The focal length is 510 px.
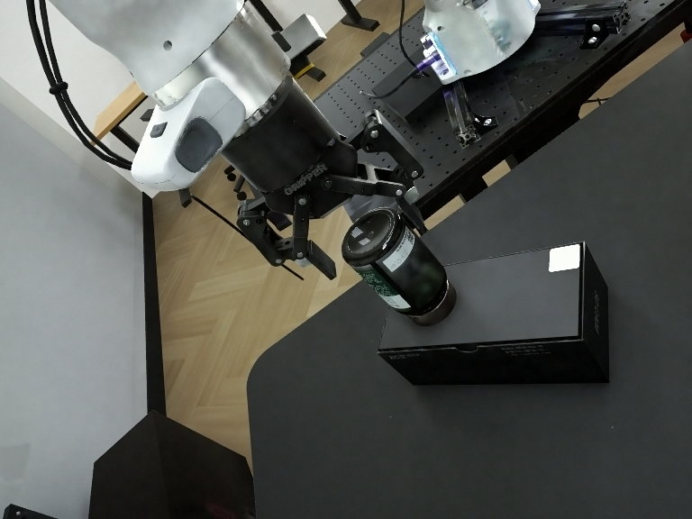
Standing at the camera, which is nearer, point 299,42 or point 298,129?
point 298,129

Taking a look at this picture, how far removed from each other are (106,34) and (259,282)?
211.8 cm

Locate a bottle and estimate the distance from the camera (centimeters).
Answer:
[392,259], 42.6 centimeters

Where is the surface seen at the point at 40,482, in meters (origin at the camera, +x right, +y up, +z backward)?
(-0.874, -0.639, -1.451)

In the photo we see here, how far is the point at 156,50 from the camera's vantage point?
291mm

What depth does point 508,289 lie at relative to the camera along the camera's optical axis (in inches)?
18.28

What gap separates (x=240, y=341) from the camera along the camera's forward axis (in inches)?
85.60

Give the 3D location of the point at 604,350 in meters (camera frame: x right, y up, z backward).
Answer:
(0.225, -0.079, -0.441)

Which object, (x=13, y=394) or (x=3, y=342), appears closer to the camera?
(x=13, y=394)

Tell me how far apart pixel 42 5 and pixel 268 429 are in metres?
0.516

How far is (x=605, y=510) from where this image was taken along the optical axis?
385mm

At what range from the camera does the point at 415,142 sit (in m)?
0.847

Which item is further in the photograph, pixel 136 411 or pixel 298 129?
pixel 136 411

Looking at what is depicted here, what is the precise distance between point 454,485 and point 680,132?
44.2cm

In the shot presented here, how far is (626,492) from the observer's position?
383mm

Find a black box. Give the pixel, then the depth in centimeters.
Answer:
(546, 368), 44.6 centimeters

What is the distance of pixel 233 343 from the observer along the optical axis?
219.5cm

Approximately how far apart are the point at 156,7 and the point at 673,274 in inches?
18.43

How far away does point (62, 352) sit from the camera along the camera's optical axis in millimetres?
1934
